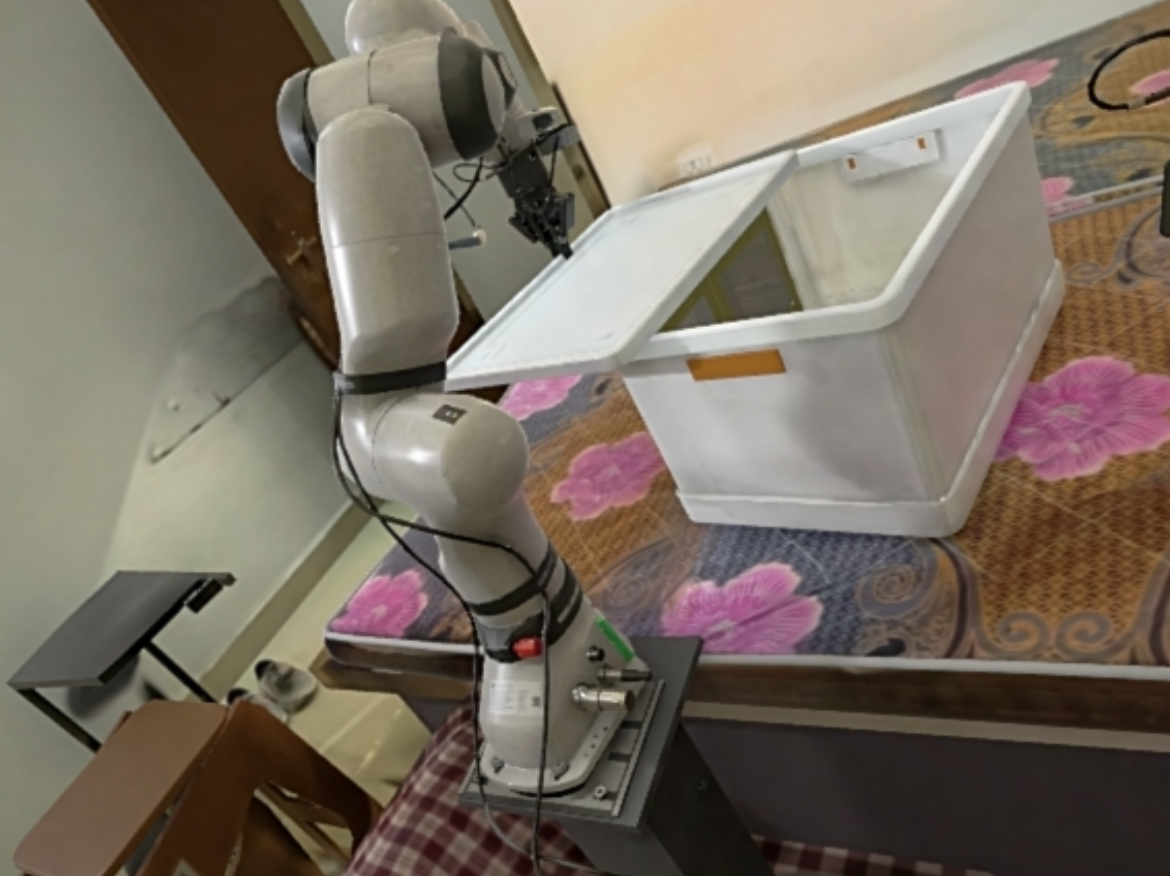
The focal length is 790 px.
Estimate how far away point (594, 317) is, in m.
1.027
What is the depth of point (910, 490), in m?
0.846
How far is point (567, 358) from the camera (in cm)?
93.2
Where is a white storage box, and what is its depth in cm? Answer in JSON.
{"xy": [836, 451], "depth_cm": 86.9}
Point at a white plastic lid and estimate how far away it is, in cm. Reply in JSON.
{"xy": [645, 234], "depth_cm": 119.6}
